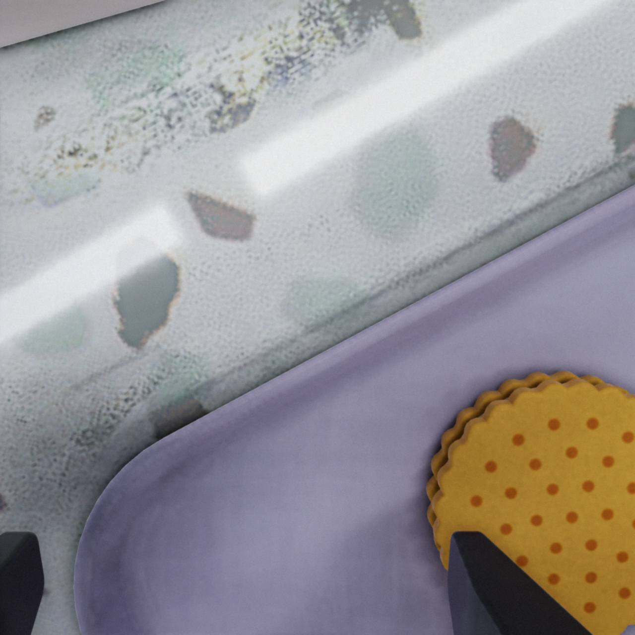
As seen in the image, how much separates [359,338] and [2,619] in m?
0.066

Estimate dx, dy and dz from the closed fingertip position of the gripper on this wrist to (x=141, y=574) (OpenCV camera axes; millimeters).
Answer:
(-23, 13, 33)

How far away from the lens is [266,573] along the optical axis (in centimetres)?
13.9

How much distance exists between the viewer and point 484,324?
0.133 meters

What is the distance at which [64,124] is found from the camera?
5.22 inches

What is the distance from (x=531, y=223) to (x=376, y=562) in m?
0.069

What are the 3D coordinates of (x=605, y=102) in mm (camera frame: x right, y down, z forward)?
(51, -38, 132)

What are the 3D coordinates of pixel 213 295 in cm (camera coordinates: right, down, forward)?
(-1.9, -0.4, 13.6)

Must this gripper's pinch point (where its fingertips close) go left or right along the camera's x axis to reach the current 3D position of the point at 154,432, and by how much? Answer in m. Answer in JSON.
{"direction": "left", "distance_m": 0.020}

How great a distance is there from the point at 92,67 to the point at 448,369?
83 millimetres

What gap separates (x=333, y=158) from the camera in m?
0.133

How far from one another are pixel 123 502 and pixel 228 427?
0.023 m

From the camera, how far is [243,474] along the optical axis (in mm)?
137

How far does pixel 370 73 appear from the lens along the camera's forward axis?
13.1 centimetres

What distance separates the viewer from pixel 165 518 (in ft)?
0.453

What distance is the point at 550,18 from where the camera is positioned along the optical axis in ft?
0.427

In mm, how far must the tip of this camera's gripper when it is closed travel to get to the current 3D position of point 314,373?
33

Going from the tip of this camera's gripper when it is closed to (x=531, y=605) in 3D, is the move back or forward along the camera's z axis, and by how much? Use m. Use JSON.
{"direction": "back", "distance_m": 0.022}

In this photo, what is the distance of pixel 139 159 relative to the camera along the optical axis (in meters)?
0.133

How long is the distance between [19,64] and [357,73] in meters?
0.060

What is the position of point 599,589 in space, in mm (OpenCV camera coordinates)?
(48, 47, 127)

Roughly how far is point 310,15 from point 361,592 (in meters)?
0.106
